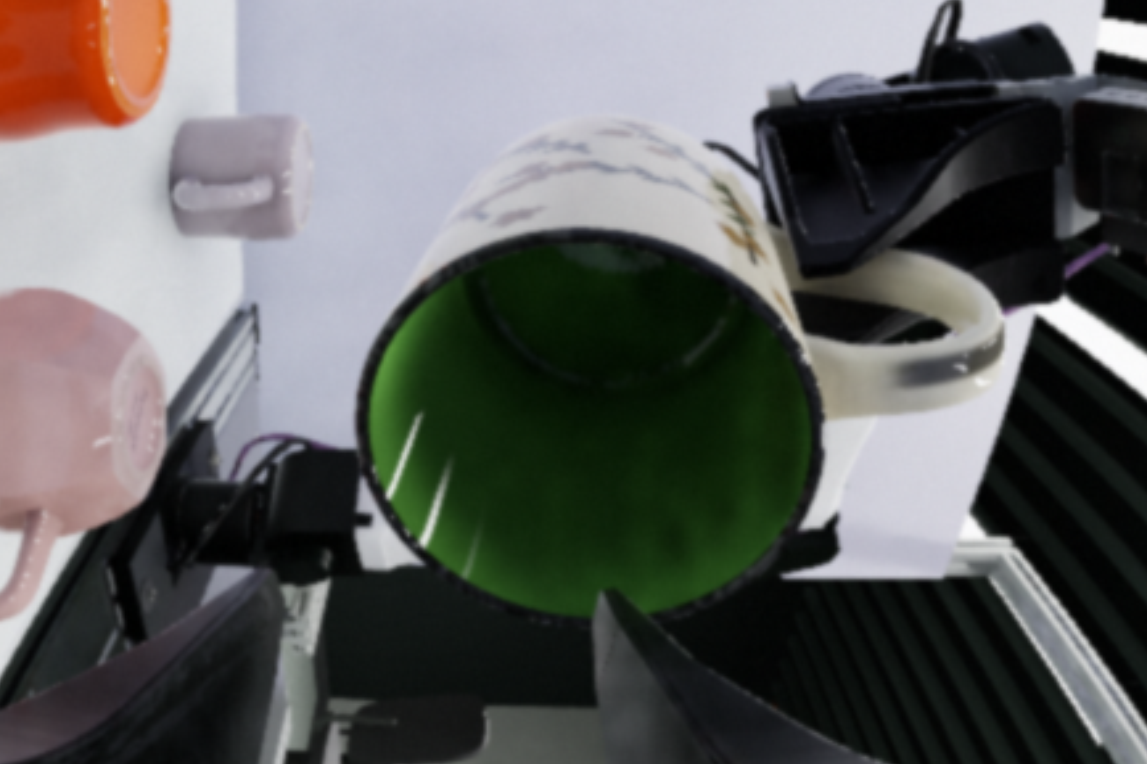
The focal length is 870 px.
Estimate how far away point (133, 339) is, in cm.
25.1
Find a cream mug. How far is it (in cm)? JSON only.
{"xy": [582, 456], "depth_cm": 26.4}
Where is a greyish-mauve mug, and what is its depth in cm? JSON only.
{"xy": [255, 196], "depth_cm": 54.0}
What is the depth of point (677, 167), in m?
0.195
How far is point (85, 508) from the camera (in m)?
0.248
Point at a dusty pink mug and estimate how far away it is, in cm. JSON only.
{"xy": [85, 424], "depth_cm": 23.2}
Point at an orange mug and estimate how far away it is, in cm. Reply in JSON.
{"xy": [64, 25], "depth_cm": 23.8}
